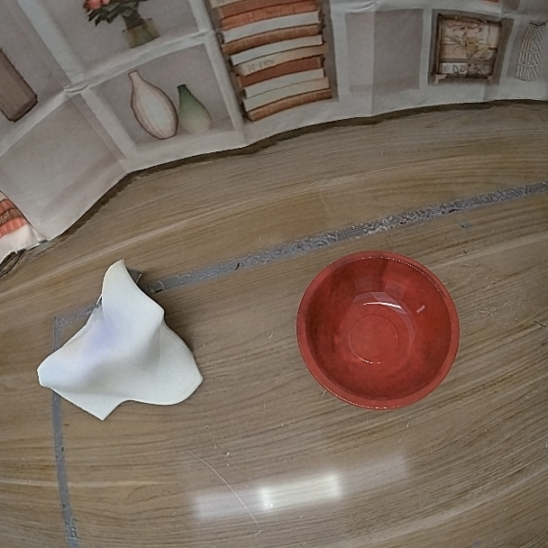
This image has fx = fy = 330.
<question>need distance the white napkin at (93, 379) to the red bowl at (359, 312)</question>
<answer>Around 31.1 cm.</answer>
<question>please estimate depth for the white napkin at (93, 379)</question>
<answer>Its depth is about 31.7 cm.</answer>
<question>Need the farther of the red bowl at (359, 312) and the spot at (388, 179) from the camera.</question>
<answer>The spot at (388, 179).</answer>
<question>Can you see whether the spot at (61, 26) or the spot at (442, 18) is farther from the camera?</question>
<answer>The spot at (442, 18) is more distant.</answer>
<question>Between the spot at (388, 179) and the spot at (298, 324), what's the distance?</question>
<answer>27.3 cm or so.</answer>
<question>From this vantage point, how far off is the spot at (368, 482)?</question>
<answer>The depth is 28.2 cm.</answer>
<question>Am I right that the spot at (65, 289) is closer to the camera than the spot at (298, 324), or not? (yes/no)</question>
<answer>No.</answer>
